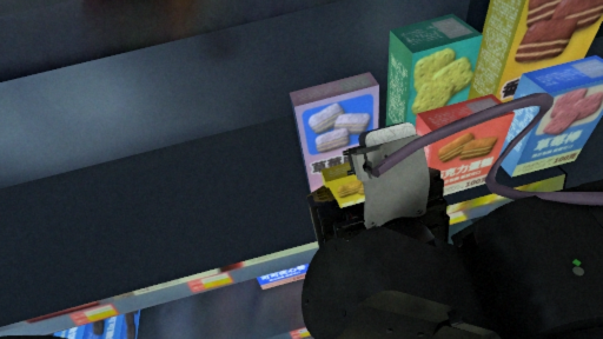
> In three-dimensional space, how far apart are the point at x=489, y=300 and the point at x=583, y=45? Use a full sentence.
The real-world distance between the point at x=489, y=300 and the point at x=583, y=45 is approximately 363 mm.
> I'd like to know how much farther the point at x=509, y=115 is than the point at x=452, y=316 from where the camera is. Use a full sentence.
The point at x=509, y=115 sits deeper in the scene than the point at x=452, y=316, by 171 mm.
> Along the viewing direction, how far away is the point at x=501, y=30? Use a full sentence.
The range from the camera to the point at x=501, y=30 is 372 mm.
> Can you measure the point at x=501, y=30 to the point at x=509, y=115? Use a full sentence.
Going straight from the point at x=501, y=30 to the point at x=509, y=115 covers 104 mm.
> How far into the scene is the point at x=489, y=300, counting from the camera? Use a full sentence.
The point at x=489, y=300 sits 193 mm from the camera.
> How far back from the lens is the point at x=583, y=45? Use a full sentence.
The point at x=583, y=45 lies at roughly 386 mm from the camera.
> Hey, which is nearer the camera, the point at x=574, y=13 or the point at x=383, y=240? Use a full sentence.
The nearer to the camera, of the point at x=574, y=13 and the point at x=383, y=240, is the point at x=383, y=240.
